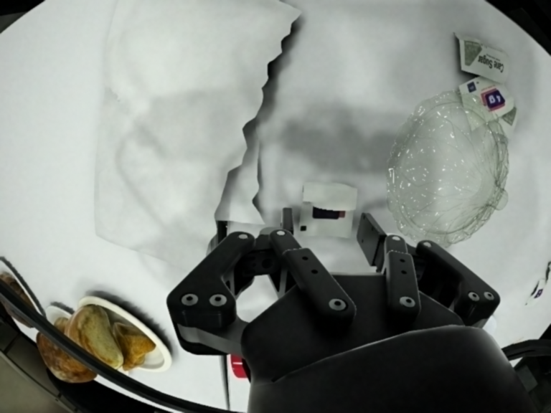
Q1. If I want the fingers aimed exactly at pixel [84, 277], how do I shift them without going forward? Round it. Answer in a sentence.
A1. Adjust 27 cm left and 9 cm down.

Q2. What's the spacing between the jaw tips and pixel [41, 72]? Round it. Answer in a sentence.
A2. I estimate 31 cm.

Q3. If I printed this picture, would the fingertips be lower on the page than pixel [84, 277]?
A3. No.

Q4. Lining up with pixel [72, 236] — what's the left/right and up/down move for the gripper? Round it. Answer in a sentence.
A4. Shift it 26 cm left and 3 cm down.

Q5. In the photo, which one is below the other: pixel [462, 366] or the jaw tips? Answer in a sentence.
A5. Pixel [462, 366] appears below the jaw tips in the photo.

